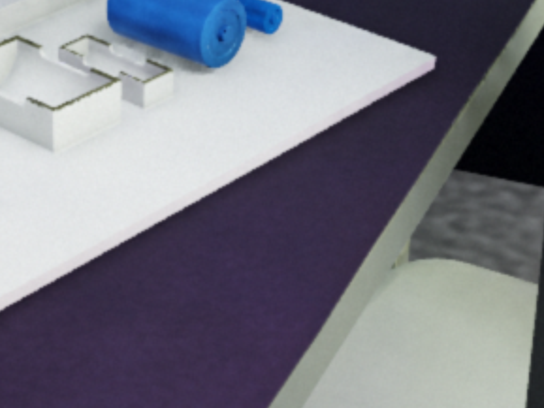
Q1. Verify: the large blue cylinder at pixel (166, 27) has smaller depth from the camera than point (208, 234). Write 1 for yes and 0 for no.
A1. 0

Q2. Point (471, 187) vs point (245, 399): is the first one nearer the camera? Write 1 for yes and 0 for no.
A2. 0

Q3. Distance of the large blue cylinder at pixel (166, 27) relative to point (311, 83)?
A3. About 7.0 cm

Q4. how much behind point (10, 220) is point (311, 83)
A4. About 10.3 cm

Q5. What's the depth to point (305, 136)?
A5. About 72.2 cm

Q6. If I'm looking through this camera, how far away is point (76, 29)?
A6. About 80.2 cm

